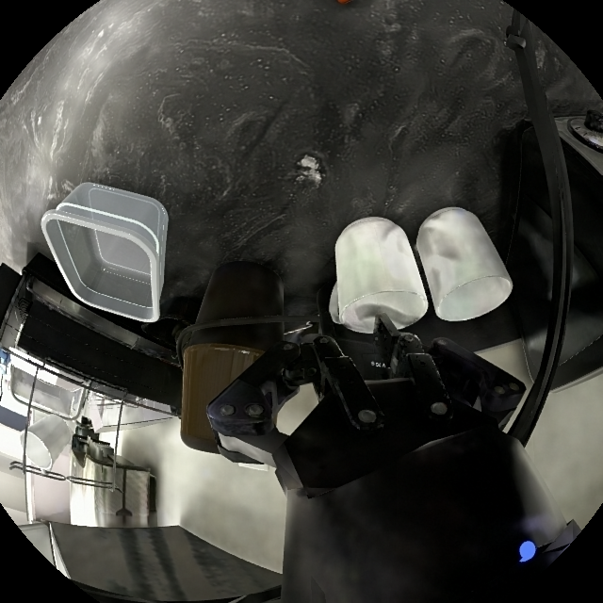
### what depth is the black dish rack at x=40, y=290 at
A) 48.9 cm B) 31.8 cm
B

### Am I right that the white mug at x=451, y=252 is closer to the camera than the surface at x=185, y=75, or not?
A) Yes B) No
B

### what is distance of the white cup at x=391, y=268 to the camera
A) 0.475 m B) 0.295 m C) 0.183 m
C

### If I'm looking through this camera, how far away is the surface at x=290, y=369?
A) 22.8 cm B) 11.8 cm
B

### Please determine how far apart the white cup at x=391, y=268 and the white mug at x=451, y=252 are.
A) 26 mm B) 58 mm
B

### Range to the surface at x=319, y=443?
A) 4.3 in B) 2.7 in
B

